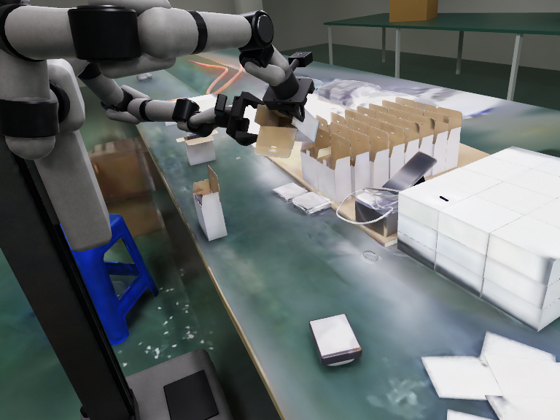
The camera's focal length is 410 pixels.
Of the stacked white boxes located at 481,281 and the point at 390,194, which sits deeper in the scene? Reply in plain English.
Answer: Out of the stacked white boxes located at 481,281 and the point at 390,194, the one further from the camera is the point at 390,194.
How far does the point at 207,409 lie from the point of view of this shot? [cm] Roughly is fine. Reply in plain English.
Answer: From where the picture was taken, the point at 207,409 is about 135 centimetres away.
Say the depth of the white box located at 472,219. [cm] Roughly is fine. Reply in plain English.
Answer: The white box located at 472,219 appears at a camera distance of 78 centimetres.
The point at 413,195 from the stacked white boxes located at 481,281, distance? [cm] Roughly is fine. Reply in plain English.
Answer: A straight line from the point at 413,195 to the stacked white boxes located at 481,281 would be 22 centimetres long.
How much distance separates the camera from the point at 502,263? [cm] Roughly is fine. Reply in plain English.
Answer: The depth at the point at 502,263 is 73 centimetres.
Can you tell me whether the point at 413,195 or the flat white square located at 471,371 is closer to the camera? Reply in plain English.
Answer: Of the point at 413,195 and the flat white square located at 471,371, the shallower in depth is the flat white square located at 471,371.
